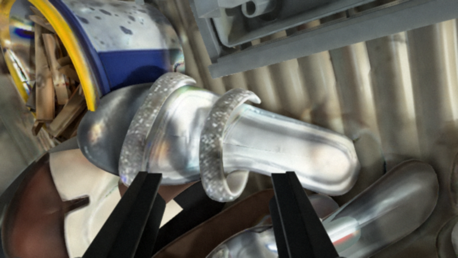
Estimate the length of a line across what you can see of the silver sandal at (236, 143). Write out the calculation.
Physical size ≈ 23.8 cm
Edge pixels: (82, 118), (359, 163)
Size in the image = √((359 - 82)² + (163 - 118)²) = 281 px
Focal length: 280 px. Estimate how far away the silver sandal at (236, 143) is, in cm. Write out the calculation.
Depth = focal length × physical size / size in the image = 280 × 23.8 / 281 = 23.7 cm
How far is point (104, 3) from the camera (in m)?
0.249
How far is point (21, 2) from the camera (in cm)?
23.8
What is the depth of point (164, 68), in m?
0.269
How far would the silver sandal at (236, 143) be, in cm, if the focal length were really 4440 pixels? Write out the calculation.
Depth = focal length × physical size / size in the image = 4440 × 23.8 / 281 = 376.1 cm
